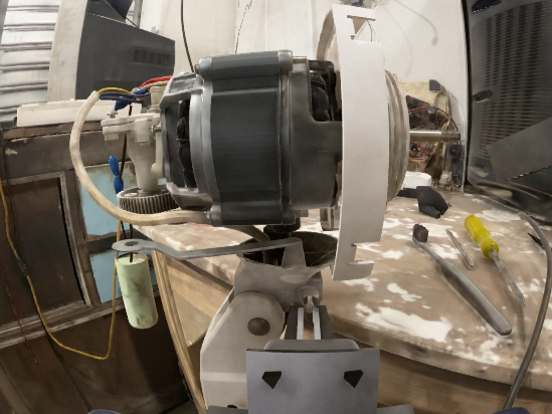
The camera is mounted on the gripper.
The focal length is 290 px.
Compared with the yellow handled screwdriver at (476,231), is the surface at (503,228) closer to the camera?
no
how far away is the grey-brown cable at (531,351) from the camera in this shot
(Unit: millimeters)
109 millimeters
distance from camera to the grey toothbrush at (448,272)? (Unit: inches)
8.8 inches
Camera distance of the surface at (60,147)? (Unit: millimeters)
495 millimeters
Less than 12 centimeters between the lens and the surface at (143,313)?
no
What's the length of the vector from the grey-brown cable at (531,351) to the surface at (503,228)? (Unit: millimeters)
300 millimeters
